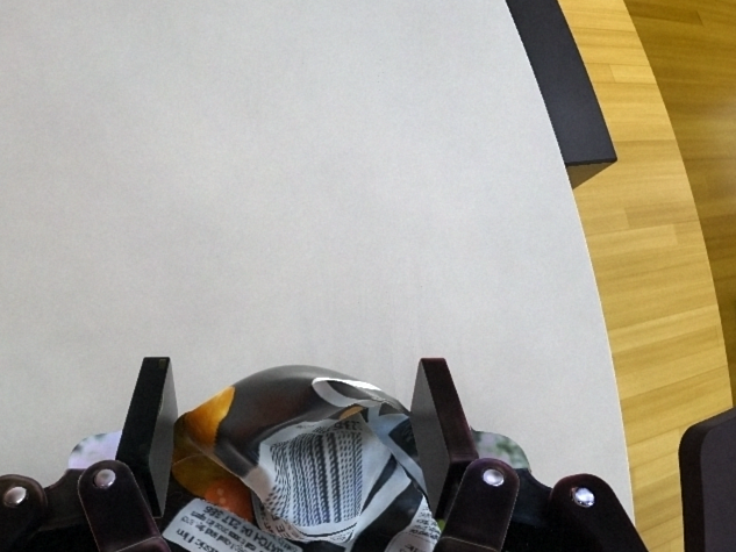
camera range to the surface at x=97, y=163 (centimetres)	30
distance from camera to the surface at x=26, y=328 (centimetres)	27
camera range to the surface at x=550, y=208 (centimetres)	36
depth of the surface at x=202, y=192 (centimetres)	31
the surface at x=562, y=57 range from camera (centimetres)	40
